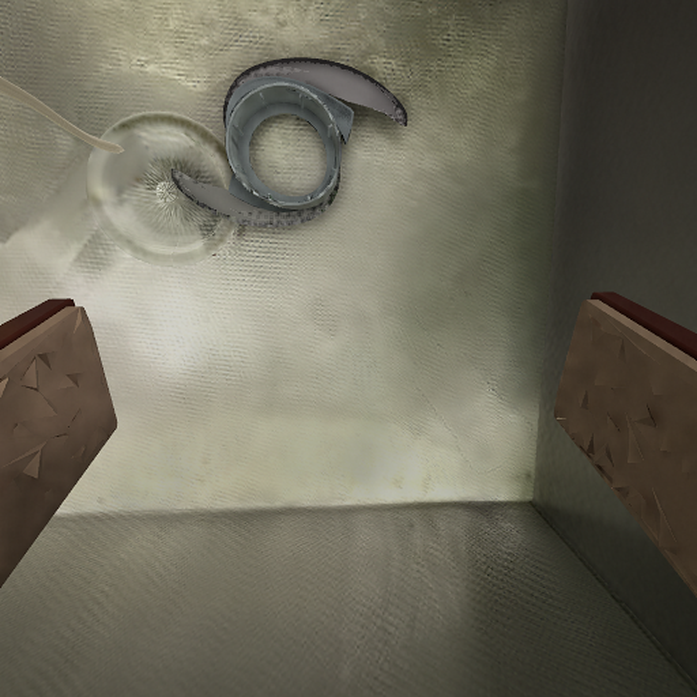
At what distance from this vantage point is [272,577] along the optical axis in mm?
232

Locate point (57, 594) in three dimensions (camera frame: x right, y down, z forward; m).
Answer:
(-0.149, 0.126, 0.221)

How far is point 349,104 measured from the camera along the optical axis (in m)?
0.257

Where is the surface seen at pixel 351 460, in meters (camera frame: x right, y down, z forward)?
(0.002, 0.077, 0.295)

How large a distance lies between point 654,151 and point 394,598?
24.4 cm

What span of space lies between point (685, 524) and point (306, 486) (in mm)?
267

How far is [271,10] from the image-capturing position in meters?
0.245

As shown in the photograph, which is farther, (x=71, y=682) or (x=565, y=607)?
(x=565, y=607)

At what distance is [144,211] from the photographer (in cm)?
27.6

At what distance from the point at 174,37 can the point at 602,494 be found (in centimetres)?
34.7

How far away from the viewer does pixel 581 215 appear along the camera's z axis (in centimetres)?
24.6

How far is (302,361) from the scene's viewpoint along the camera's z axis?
0.926 feet

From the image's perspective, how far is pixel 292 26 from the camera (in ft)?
0.812

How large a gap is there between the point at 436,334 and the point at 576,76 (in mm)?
167

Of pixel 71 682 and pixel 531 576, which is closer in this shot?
pixel 71 682

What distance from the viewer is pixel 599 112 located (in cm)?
22.9

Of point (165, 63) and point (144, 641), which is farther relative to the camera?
point (165, 63)
